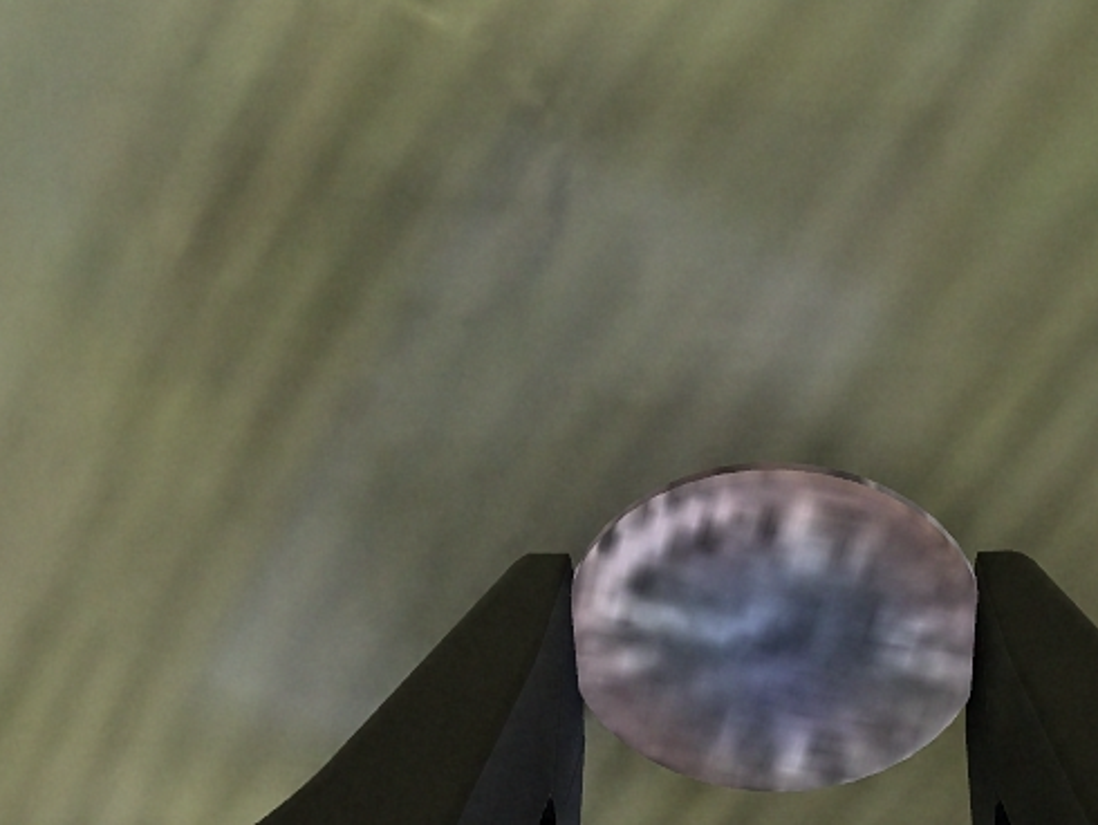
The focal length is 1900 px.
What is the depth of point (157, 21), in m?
0.12
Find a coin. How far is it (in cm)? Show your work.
Pixel: (749, 584)
Edges: (574, 626), (974, 626)
Apparent size = 974 - 574 = 400 px
Physical size ≈ 2.4 cm
Depth = focal length × physical size / apparent size = 1900 × 2.4 / 400 = 11.4 cm
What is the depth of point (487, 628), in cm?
9.9
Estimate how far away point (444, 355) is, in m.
0.13
